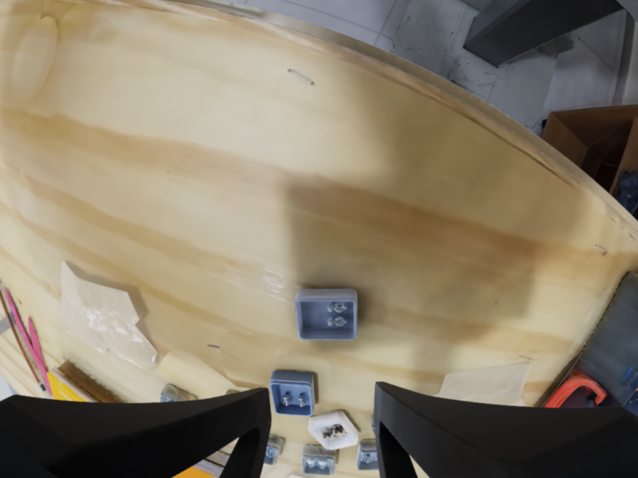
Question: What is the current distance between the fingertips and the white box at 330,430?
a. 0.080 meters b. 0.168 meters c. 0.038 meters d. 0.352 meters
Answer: a

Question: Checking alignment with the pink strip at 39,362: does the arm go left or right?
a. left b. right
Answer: a

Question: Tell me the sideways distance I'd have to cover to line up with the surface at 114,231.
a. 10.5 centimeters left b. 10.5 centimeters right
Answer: a

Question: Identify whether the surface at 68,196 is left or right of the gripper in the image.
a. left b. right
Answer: a

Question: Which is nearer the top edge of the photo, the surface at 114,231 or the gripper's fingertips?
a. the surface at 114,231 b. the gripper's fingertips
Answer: a

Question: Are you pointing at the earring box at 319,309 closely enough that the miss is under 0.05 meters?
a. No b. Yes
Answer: b

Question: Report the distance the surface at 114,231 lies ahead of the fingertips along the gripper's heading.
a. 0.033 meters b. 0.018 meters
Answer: a

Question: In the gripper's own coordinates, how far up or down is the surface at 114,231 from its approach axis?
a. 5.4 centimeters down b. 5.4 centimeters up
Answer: b

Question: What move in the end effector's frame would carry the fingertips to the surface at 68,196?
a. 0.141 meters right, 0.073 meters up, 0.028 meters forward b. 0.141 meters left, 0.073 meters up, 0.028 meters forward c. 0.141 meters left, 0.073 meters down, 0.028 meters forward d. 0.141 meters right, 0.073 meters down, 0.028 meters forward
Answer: b

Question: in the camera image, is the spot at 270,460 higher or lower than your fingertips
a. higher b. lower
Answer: b

